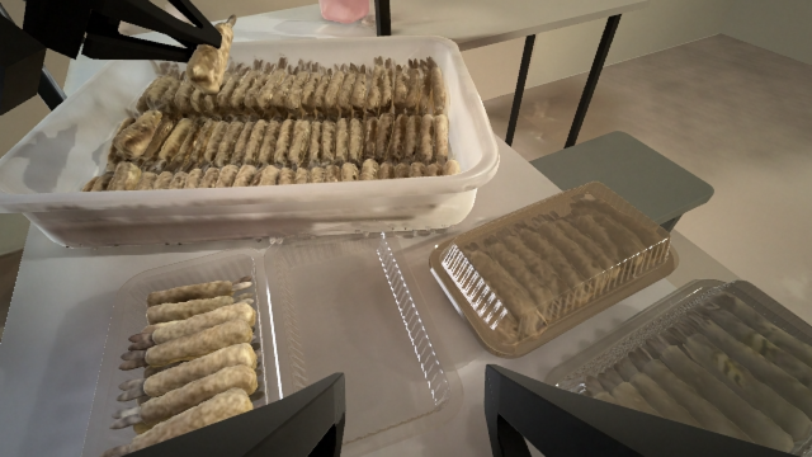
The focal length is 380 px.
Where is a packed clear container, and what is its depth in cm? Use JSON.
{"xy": [503, 293], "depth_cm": 26.1}
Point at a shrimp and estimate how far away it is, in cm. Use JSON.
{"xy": [230, 333], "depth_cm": 26.7}
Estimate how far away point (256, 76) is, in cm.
51.8
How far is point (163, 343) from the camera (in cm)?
26.4
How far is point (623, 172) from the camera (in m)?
0.986
